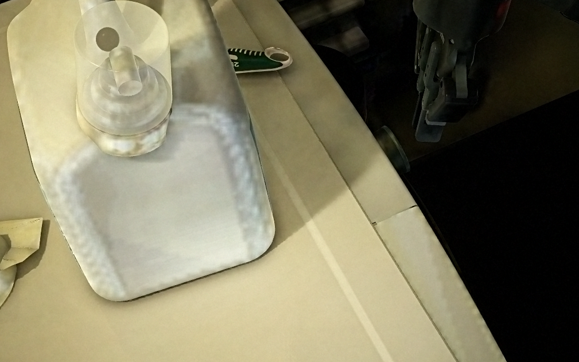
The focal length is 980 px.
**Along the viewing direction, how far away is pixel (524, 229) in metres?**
2.026 m

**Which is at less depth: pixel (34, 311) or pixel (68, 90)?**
pixel (68, 90)

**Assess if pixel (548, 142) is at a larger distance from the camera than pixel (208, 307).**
yes

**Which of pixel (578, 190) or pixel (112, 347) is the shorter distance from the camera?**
pixel (112, 347)

